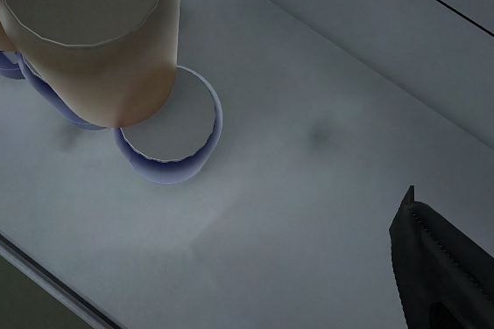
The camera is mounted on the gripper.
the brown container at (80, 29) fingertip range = 0.078 m
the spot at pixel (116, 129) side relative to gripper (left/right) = left
